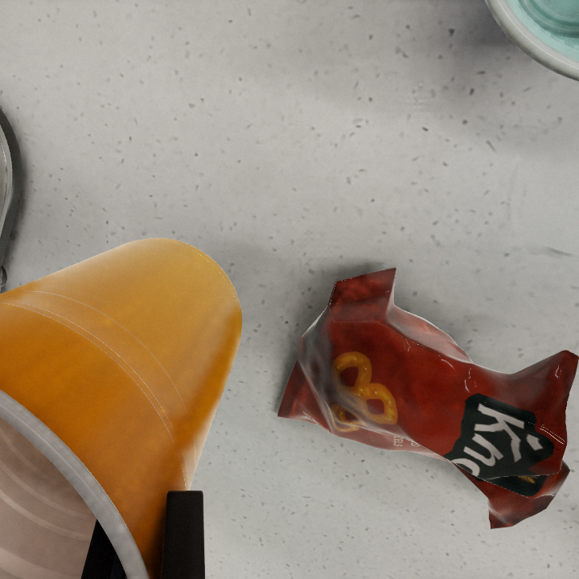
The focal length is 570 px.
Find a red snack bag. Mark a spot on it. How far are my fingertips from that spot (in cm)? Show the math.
Where the fingertips would meet: at (156, 529), depth ≈ 11.4 cm
Red snack bag: at (440, 394), depth ≈ 24.2 cm
Forward = object depth - fingertip depth = 24.2 - 11.4 = 12.8 cm
Right of the fingertips ≈ 10.9 cm
Down from the fingertips ≈ -0.3 cm
Distance = √(forward² + right² + down²) = √(12.8² + 10.9² + (-0.3)²) = 16.8 cm
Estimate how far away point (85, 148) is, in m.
0.354
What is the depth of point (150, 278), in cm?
15.6
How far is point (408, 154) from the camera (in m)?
0.284
